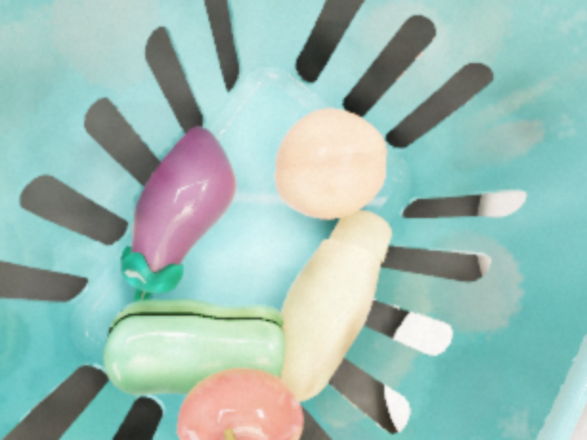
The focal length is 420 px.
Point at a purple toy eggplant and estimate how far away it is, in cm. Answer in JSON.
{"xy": [171, 201], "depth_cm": 17.5}
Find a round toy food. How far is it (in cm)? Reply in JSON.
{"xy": [322, 155], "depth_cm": 18.0}
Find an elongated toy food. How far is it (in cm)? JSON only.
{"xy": [333, 280], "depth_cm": 18.7}
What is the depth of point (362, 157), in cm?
18.3
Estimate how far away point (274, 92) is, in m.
0.23
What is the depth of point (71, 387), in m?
0.20
